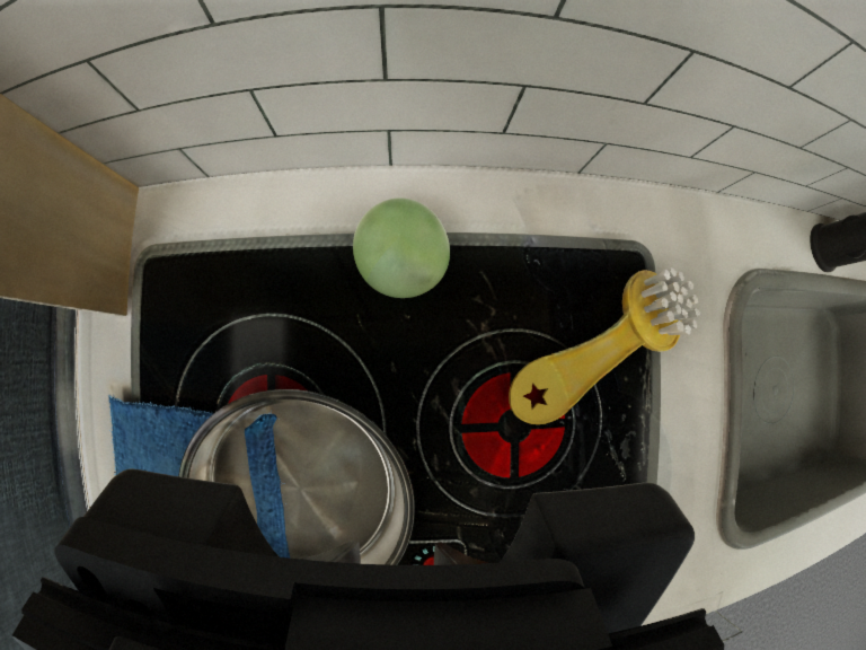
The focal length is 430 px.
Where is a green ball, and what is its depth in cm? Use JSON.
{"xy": [405, 248], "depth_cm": 15.7}
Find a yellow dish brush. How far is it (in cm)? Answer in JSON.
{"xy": [582, 363], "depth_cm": 19.1}
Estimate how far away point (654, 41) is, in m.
0.100
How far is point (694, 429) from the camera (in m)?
0.206
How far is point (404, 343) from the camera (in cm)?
19.5
